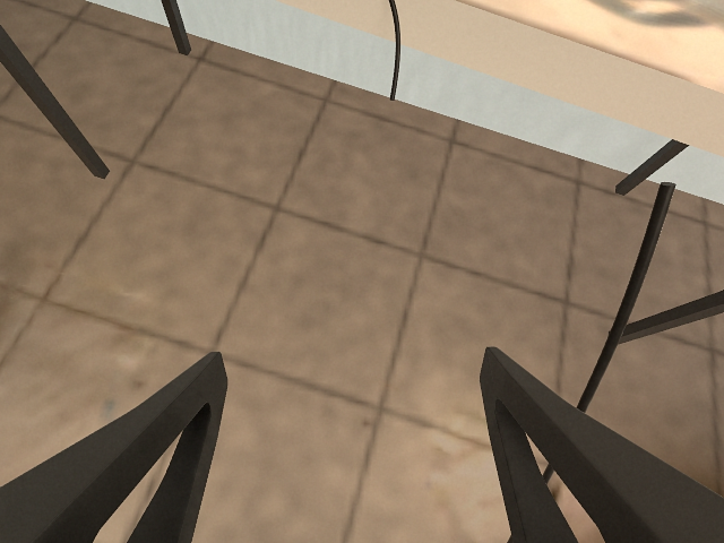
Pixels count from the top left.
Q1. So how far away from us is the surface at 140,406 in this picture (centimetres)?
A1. 9.1 centimetres

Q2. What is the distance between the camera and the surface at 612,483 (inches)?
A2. 2.5 inches

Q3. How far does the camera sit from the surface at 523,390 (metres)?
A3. 0.094 metres

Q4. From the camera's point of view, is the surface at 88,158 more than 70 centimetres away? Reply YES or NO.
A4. YES

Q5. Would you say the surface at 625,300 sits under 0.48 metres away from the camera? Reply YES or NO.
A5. YES

